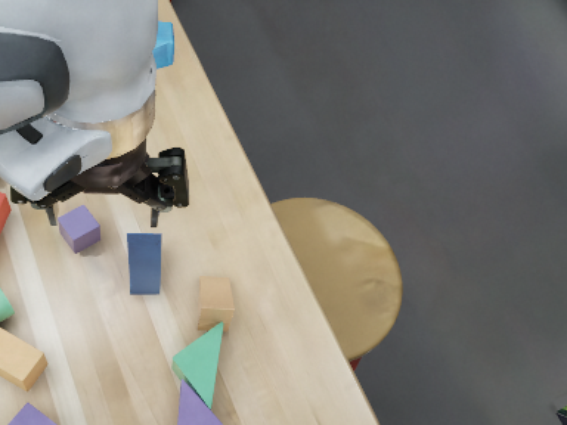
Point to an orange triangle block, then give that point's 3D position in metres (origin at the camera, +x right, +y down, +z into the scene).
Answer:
[219, 291], at (-0.077, 0.094, 0.820)

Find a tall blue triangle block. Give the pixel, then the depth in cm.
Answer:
[139, 250], 74.3 cm

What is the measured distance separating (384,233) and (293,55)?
752 millimetres

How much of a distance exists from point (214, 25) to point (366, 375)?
1338 millimetres

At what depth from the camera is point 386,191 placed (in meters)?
2.243

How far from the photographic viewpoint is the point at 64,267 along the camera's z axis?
84.1 centimetres

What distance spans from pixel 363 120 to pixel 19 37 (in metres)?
2.061

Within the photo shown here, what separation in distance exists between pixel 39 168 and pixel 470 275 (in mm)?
1862

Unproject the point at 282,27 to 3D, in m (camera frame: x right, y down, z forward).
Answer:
(-0.003, -0.679, 2.518)

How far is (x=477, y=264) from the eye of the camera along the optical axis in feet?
7.108

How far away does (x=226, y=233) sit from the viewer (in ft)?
2.968

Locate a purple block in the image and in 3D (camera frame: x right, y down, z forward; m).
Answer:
(80, 229), at (-0.246, 0.021, 0.829)

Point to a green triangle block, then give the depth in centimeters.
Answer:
(197, 360), 77.4 centimeters

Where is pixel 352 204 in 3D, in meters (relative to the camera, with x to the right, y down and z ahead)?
(0.219, -0.026, 2.195)

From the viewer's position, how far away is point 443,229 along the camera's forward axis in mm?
2209

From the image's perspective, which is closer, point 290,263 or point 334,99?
point 290,263

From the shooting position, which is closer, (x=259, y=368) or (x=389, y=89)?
(x=259, y=368)

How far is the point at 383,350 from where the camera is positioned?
1971mm

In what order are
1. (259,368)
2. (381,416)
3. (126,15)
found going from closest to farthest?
(126,15), (259,368), (381,416)

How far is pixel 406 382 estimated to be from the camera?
1936mm

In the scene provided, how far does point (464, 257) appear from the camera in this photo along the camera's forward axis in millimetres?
2171
